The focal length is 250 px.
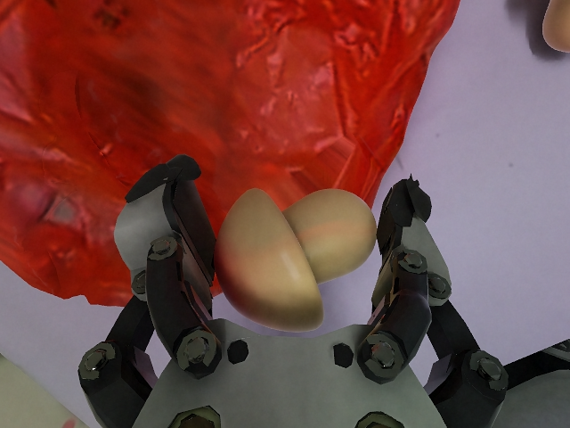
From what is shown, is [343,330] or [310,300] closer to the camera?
[343,330]

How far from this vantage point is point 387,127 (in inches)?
7.47

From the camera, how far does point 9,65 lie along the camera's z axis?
176mm

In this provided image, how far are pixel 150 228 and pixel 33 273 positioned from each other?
154 millimetres

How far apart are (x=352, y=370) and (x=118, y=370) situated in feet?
0.199

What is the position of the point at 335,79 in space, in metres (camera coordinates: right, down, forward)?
(0.039, -0.104, 0.197)

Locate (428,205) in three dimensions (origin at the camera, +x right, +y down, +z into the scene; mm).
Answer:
(56, -3, 100)

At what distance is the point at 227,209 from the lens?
0.224 meters

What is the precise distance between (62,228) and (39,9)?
14.9 centimetres

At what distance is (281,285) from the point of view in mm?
86

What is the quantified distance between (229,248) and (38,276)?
0.533 ft

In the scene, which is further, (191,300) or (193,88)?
(193,88)

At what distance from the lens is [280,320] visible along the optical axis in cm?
9.4

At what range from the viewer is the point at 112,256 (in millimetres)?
201

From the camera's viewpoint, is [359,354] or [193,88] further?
[193,88]

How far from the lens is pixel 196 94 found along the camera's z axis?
21.0cm

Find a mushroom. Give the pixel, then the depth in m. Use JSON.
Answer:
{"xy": [327, 229], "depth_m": 0.103}

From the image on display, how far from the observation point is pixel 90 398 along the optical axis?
6.3cm
